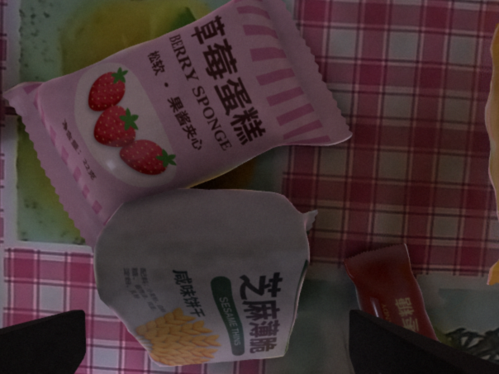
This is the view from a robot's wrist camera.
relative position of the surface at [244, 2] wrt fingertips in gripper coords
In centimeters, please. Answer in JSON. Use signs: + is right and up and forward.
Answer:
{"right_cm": 0.8, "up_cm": 10.2, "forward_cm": 0.9}
